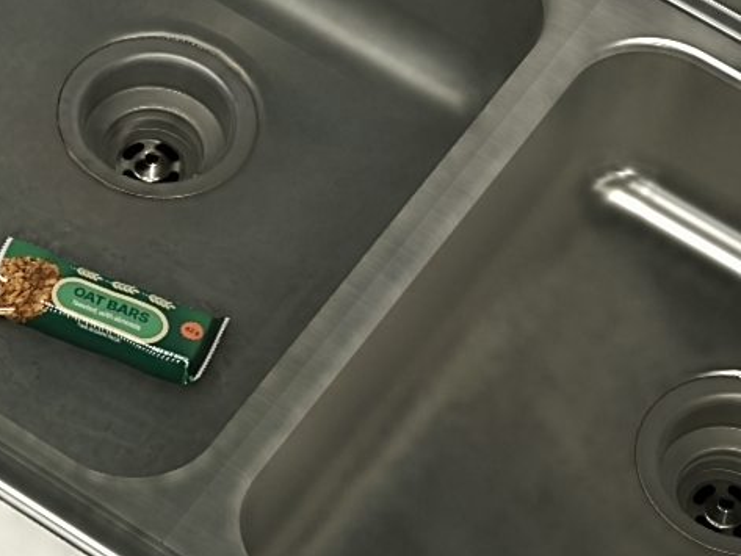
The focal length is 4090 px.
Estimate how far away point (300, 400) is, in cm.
205.4
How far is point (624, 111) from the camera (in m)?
2.24
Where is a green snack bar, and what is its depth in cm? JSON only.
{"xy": [107, 329], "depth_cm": 219.5}
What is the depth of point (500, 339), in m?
2.22
